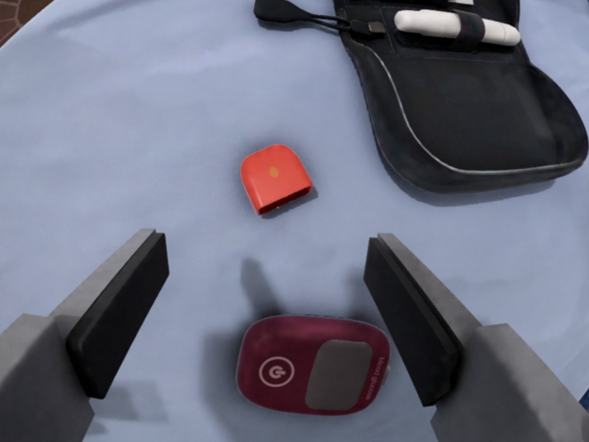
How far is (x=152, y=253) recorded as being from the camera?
6.8cm

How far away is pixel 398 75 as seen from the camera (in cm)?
16.0

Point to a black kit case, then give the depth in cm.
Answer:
[425,88], 16.1 cm

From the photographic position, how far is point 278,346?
0.143 meters

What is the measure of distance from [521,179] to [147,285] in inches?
6.71

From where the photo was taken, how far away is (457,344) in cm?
4.3

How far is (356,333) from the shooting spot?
15.1 cm

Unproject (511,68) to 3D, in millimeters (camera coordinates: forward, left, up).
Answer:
(178, -154, 107)

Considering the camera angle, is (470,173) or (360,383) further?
(360,383)

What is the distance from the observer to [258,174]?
5.49 inches

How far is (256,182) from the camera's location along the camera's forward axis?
0.139m

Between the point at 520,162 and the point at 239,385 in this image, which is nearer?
the point at 239,385

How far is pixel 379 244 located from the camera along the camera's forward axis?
0.078 metres

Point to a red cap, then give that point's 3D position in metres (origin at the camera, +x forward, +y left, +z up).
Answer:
(284, 179), at (0.140, 0.004, 0.018)

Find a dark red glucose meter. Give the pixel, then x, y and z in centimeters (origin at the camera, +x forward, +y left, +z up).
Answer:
(344, 365), at (14.9, -2.6, -7.0)

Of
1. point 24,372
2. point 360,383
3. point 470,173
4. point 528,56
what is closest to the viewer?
point 24,372

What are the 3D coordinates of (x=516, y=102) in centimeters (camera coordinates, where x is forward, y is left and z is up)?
(17.2, -14.7, 7.8)

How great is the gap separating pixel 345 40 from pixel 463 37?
0.237ft

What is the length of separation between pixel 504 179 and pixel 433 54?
0.085m

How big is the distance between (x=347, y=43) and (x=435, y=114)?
60 mm
